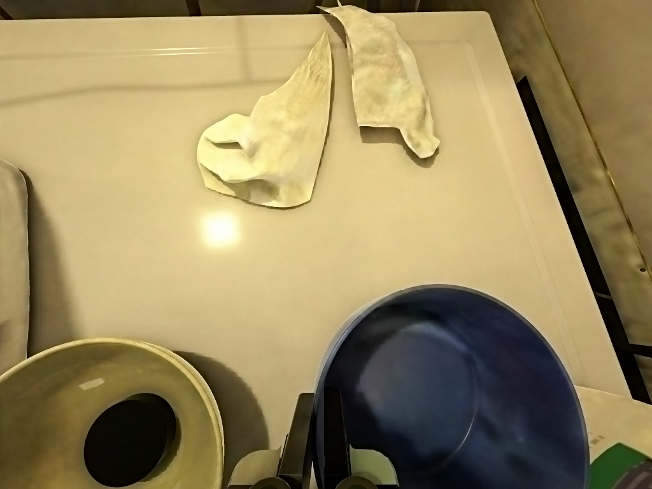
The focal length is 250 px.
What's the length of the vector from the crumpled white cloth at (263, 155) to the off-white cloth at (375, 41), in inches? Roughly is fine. 6 in
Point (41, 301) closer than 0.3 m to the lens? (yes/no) Yes
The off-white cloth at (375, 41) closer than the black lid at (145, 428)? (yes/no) No
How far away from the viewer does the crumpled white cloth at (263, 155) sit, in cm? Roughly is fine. 19 cm
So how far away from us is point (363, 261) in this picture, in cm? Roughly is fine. 22 cm
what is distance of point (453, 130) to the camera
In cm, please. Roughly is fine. 26 cm
